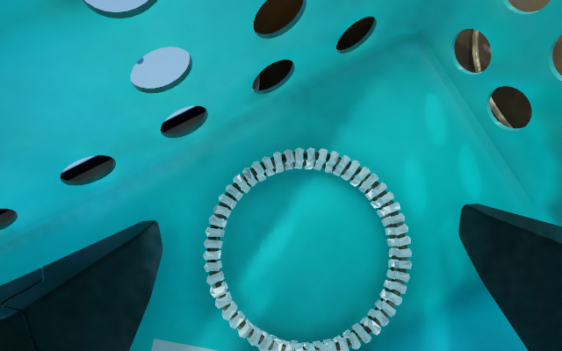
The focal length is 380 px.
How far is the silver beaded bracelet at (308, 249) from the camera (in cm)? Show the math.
True size ≈ 6.2 cm
Edges: (207, 249), (410, 249)
Size in the image = 410 - 207 = 203 px
Depth = focal length · true size / size in the image = 380 · 6.2 / 203 = 11.6 cm
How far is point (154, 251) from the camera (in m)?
0.105
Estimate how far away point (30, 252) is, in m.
0.122
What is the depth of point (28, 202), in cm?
11.0
